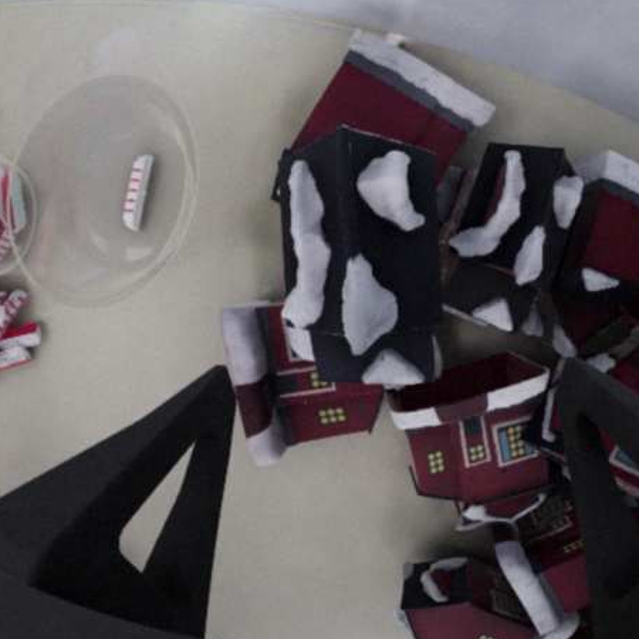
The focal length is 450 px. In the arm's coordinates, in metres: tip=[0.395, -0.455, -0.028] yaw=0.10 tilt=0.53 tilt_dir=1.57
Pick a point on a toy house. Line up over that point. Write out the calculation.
Toy house: at (482, 435)
Spot straight below the gripper: (384, 350)
Error right in the picture ≈ 0.061 m
Error up in the picture ≈ -0.066 m
Picture right, in the arm's axes = (cos(yaw), sin(yaw)) = (cos(0.10), sin(0.10)) = (0.995, 0.100)
Picture up, in the arm's axes = (-sin(yaw), cos(yaw)) = (-0.100, 0.995)
Move = error right · picture right + error up · picture up = 0.061 · (0.995, 0.100) + (-0.066) · (-0.100, 0.995) = (0.067, -0.060) m
Target = tip + move = (0.395, -0.455) + (0.067, -0.060) = (0.462, -0.515) m
Distance to move = √(0.067² + (-0.060)²) = 0.090 m
Already lined up (within 0.02 m)? 0.090 ≥ 0.02, so no
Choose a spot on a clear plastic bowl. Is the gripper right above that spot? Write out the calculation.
Clear plastic bowl: at (61, 250)
Spot straight below the gripper: (384, 350)
Error right in the picture ≈ -0.217 m
Error up in the picture ≈ 0.047 m
Picture right, in the arm's axes = (cos(yaw), sin(yaw)) = (cos(0.10), sin(0.10)) = (0.995, 0.100)
Picture up, in the arm's axes = (-sin(yaw), cos(yaw)) = (-0.100, 0.995)
Move = error right · picture right + error up · picture up = -0.217 · (0.995, 0.100) + 0.047 · (-0.100, 0.995) = (-0.221, 0.025) m
Target = tip + move = (0.395, -0.455) + (-0.221, 0.025) = (0.174, -0.430) m
Distance to move = √((-0.221)² + 0.025²) = 0.222 m
Lined up (within 0.02 m)? 0.222 ≥ 0.02, so no
